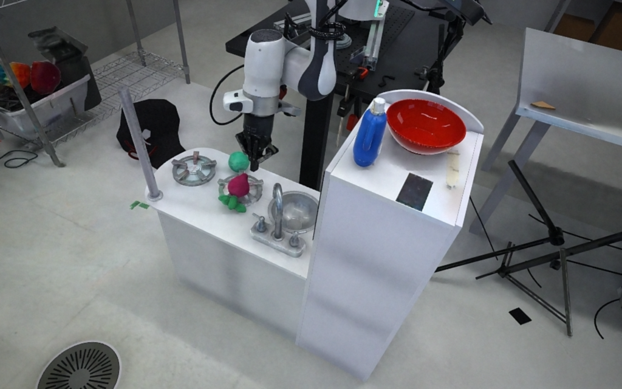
longest extent of the blue bottle at 363,157 ... 10.3 centimeters
the blue bottle at 363,157 - width ... 4.9 centimeters
farther from camera (the pink toy radish at 242,186 vs the red bowl at 440,123) ... The pink toy radish
further back: the blue bottle at 363,157 or the toy tap spout at 278,204 ... The toy tap spout
